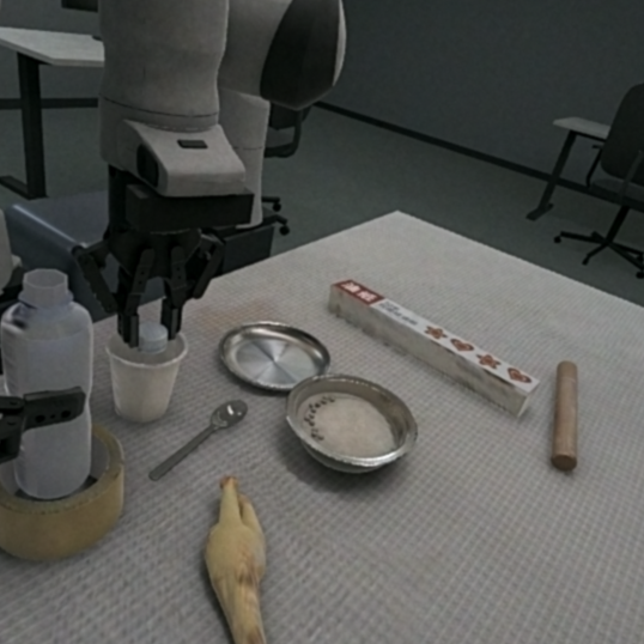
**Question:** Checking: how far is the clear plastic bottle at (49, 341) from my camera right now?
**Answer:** Roughly 33.6 centimetres

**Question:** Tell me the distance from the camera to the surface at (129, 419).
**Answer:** Roughly 54.2 centimetres

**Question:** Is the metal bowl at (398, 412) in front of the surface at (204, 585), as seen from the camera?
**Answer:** Nope

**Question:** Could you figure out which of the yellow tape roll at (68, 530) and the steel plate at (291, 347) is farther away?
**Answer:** The steel plate

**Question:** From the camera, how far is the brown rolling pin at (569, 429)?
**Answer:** Roughly 63.8 centimetres

